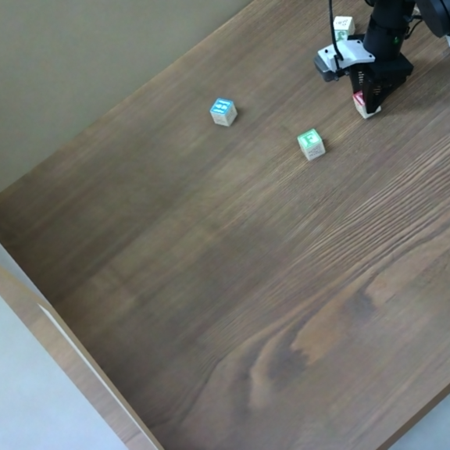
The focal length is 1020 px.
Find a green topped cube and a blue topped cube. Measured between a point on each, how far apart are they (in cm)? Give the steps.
Green topped cube: pixel (314, 144), depth ≈ 157.8 cm
Blue topped cube: pixel (227, 112), depth ≈ 167.9 cm
Difference in the image plane ≈ 14.6 cm
Depth difference = 167.9 - 157.8 = 10.1 cm
Straight-line distance = √(difference in the image plane² + depth difference²) = √(14.6² + 10.1²) = 17.8 cm
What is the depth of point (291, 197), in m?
1.57
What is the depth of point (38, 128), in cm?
173.9
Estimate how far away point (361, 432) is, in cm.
130.5
